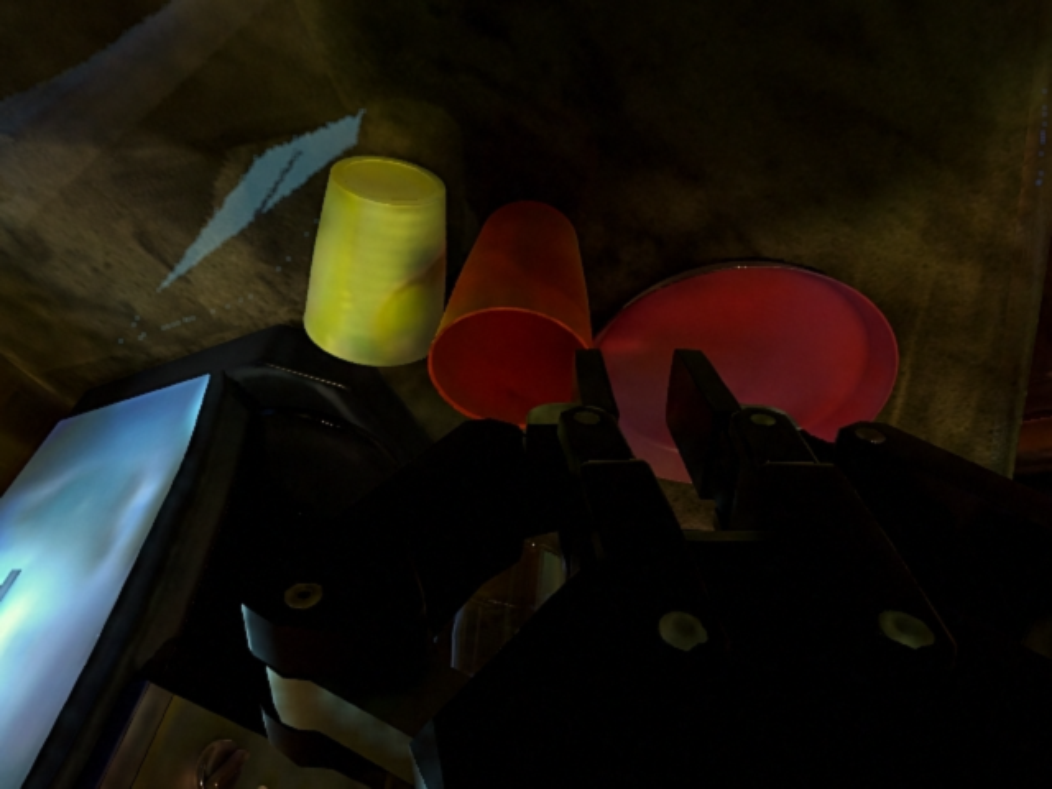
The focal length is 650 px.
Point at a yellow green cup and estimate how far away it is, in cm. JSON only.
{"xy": [370, 203], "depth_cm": 28.9}
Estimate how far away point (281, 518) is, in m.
0.521
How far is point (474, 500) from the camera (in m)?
0.132
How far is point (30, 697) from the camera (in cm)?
26.7
